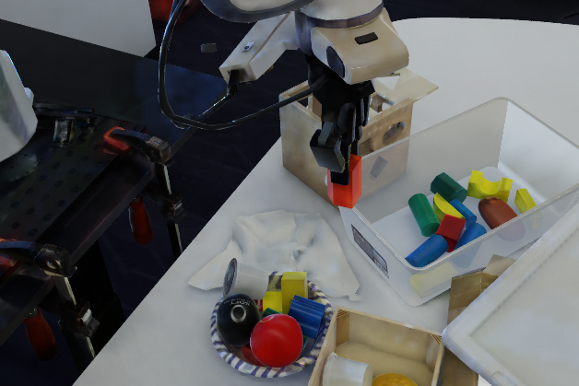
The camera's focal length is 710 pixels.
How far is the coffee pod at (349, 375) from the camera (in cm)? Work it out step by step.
Physical size ≈ 5.9 cm
Opposite edges: (322, 374), (372, 376)
Apparent size = √((372 − 322)² + (376 − 374)²) = 50 px
Distance = focal length × physical size ÷ apparent size = 710 × 5.9 ÷ 50 = 83.8 cm
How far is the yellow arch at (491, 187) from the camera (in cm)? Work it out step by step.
Physical size ≈ 6.0 cm
Opposite edges: (468, 182), (509, 192)
Apparent size = √((509 − 468)² + (192 − 182)²) = 42 px
Distance = focal length × physical size ÷ apparent size = 710 × 6.0 ÷ 42 = 101.4 cm
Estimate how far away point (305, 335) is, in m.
0.842
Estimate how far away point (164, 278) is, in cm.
96.5
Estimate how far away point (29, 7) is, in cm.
201.7
